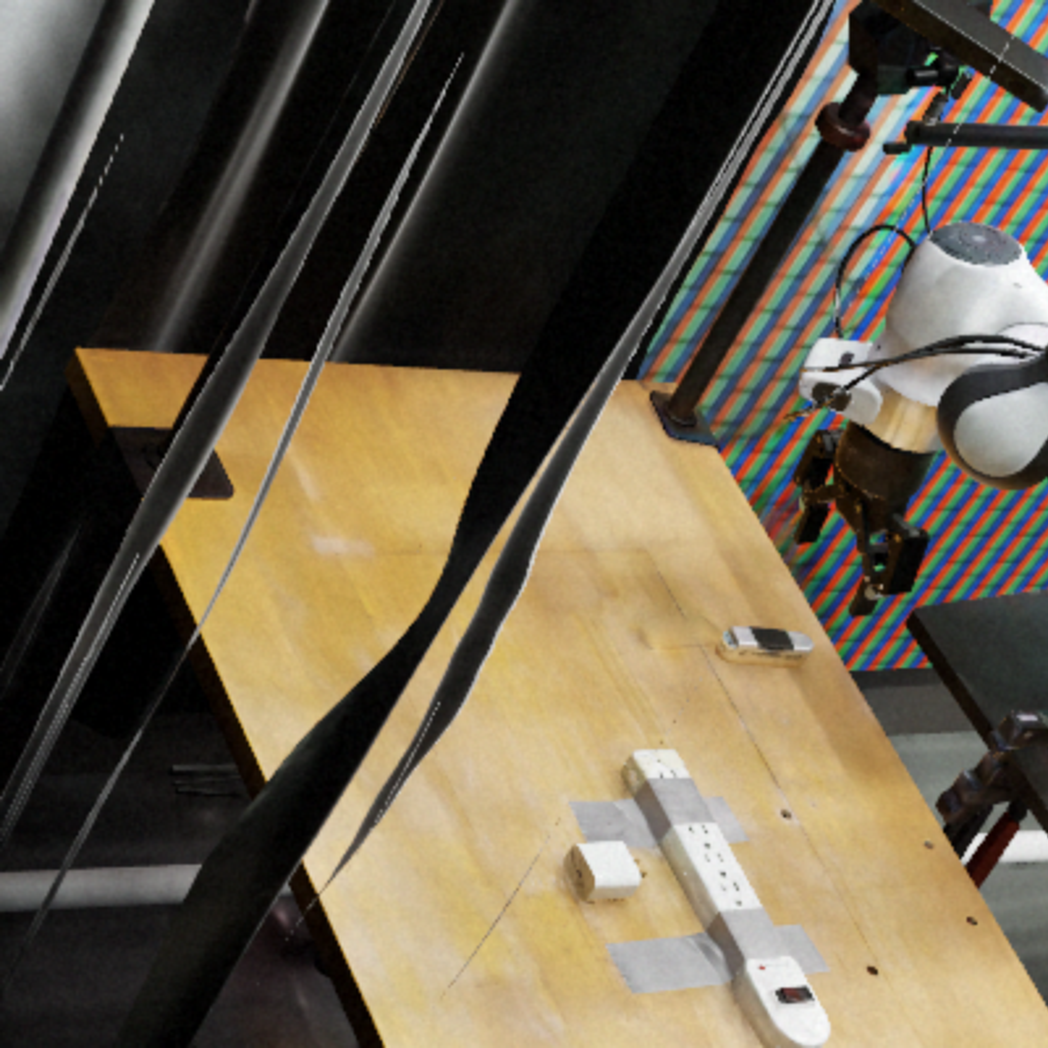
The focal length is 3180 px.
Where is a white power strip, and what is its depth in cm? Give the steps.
Position in the image: (771, 1025)
Edges: (749, 1023), (811, 987)
Span in the image = √((811 - 749)² + (1023 - 987)²) = 72 px
Real span ≈ 5.4 cm
Depth = focal length × real span / span in the image = 3180 × 5.4 / 72 = 238.5 cm
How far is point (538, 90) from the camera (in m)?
2.644
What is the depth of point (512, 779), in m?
2.433
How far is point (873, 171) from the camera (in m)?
3.054
